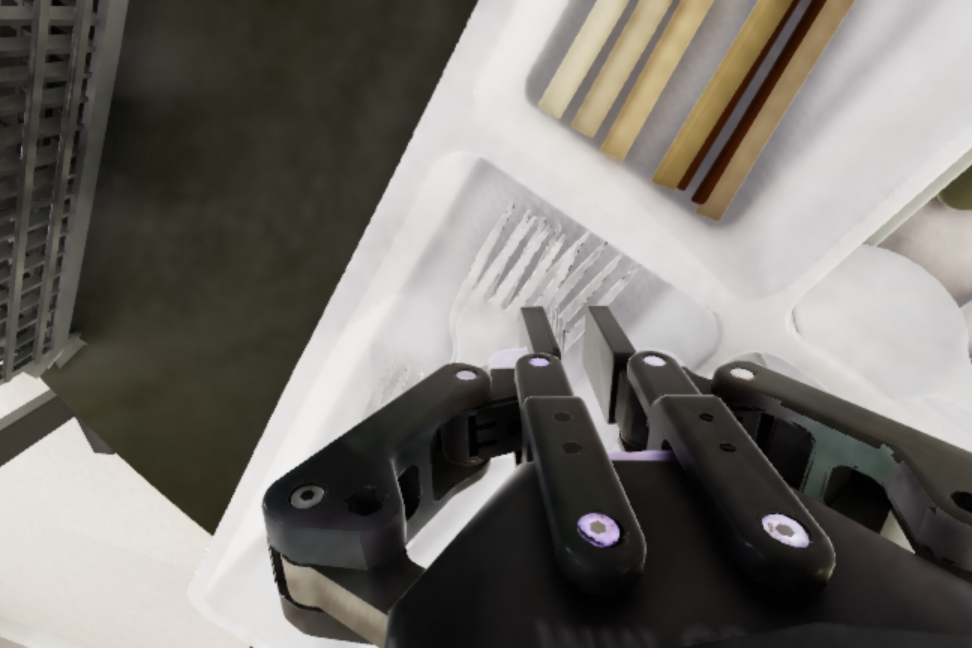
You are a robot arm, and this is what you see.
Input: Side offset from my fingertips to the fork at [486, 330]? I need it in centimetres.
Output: 2.4 centimetres left, approximately.
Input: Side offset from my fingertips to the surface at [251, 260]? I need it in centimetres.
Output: 12.2 centimetres left, approximately.
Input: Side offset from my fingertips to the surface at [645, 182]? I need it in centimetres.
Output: 2.3 centimetres right, approximately.
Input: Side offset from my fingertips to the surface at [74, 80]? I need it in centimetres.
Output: 15.9 centimetres left, approximately.
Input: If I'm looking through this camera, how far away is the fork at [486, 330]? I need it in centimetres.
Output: It's roughly 19.3 centimetres from the lens.
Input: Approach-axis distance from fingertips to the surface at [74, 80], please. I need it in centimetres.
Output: That'd be 2.6 centimetres.
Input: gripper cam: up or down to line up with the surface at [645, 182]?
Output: Up.
